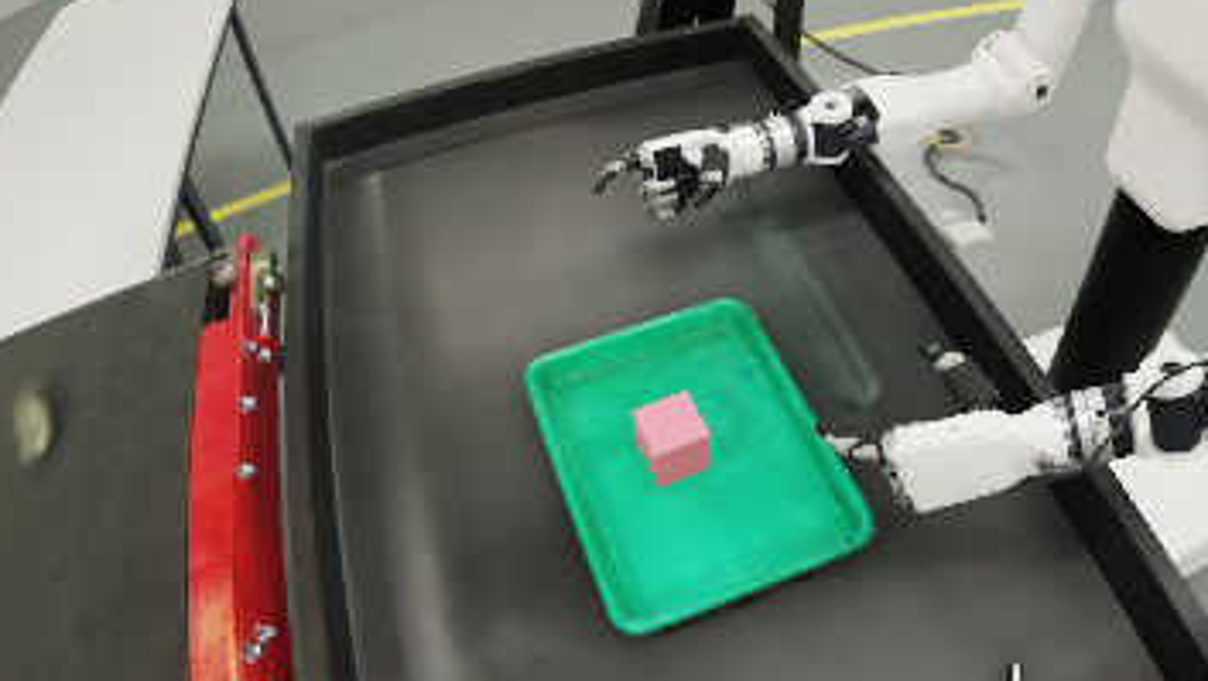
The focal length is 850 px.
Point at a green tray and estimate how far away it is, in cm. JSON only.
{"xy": [785, 477], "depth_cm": 84.2}
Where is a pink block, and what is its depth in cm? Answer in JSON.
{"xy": [679, 443], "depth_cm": 79.8}
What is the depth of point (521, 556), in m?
0.795
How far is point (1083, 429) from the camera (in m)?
0.584
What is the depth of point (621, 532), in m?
0.807
